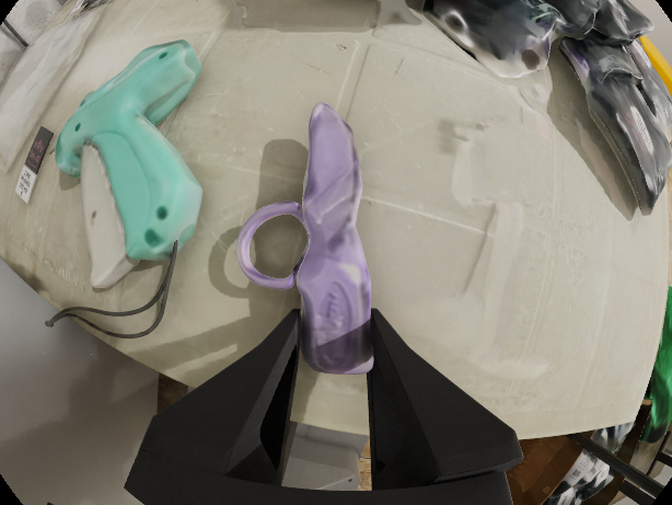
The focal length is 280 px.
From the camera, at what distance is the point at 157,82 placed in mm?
114

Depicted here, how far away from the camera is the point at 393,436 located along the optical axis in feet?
0.263

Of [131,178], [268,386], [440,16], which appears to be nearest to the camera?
[268,386]

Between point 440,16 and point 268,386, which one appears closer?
point 268,386

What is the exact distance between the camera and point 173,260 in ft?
0.381

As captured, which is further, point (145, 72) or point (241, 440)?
point (145, 72)

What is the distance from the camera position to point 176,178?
0.107m

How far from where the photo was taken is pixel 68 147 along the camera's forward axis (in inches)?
4.29

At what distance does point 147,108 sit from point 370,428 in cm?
19.4

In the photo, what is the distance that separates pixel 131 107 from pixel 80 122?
4.7cm

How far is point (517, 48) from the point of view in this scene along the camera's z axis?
0.135 metres

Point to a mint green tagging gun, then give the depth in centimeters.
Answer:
[115, 158], 10.4 centimeters

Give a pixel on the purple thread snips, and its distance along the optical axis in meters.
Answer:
(326, 179), 0.105 meters

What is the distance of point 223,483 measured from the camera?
32mm

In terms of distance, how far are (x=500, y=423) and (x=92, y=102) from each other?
23.8 centimetres

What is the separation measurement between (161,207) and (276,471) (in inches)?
4.44

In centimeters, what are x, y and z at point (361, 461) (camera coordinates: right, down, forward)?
(9.5, 78.3, 83.8)

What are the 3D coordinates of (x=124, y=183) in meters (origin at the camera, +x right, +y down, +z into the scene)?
(-0.101, -0.033, 0.104)

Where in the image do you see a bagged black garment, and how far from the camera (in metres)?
(621, 122), 0.104 metres

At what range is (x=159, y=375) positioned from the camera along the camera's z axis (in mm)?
861
